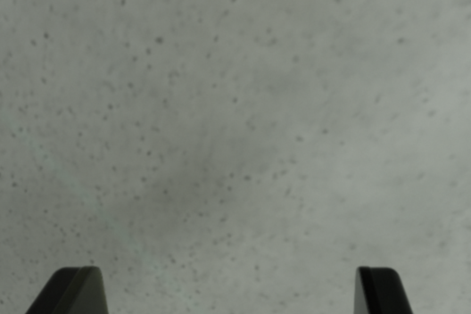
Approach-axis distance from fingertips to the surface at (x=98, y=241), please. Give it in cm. 11.4 centimetres
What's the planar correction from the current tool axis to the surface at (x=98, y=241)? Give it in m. 0.072 metres to the left, 0.062 metres down
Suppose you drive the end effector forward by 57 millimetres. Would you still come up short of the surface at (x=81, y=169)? yes
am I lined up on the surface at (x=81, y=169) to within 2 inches no
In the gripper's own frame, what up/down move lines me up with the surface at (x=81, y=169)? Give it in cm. 2.8 centimetres down
